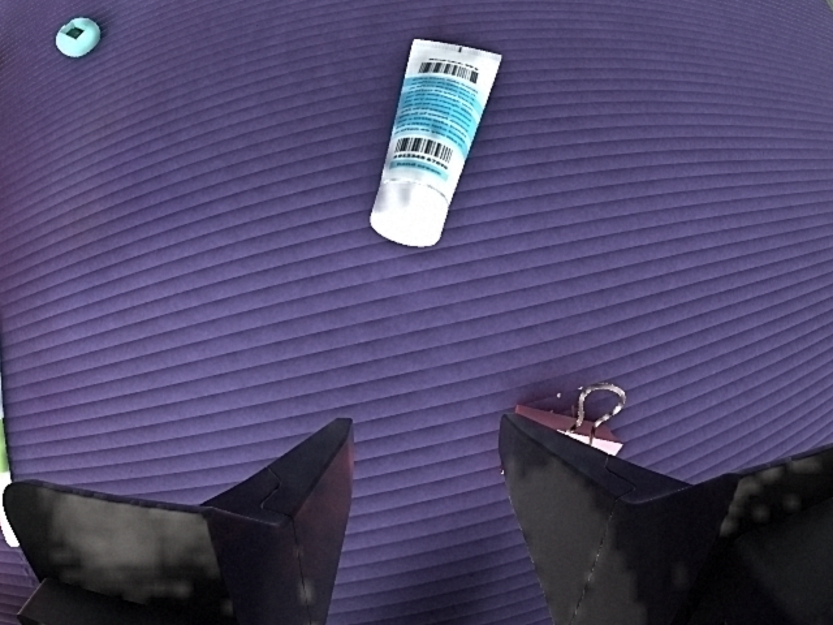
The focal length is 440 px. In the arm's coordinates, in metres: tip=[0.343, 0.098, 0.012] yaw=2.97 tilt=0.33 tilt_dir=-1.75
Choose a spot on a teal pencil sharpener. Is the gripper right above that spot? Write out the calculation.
Teal pencil sharpener: at (74, 43)
Where the gripper would land: (407, 401)
Offset right in the image ~ -0.213 m
Offset up in the image ~ 0.229 m
Image right, in the arm's axes = (cos(yaw), sin(yaw)) = (cos(2.97), sin(2.97)) = (-0.985, 0.171)
Image up, in the arm's axes = (-sin(yaw), cos(yaw)) = (-0.171, -0.985)
Move = offset right * image right + offset up * image up = -0.213 * (-0.985, 0.171) + 0.229 * (-0.171, -0.985) = (0.171, -0.262) m
Goal = tip + move = (0.343, 0.098) + (0.171, -0.262) = (0.514, -0.164) m
Distance to move = sqrt(0.171**2 + (-0.262)**2) = 0.313 m
Lined up (within 0.02 m)? 0.313 >= 0.02, so no
